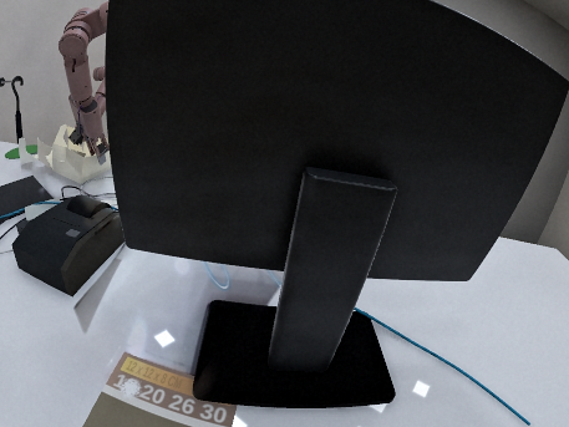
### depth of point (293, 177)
212 mm

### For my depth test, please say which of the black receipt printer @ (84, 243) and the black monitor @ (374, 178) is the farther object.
the black receipt printer

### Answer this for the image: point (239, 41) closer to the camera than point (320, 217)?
yes

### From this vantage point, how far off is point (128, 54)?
156 mm

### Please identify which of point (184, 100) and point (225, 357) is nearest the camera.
point (184, 100)

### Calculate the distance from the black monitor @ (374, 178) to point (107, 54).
216 mm

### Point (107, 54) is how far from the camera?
155 mm

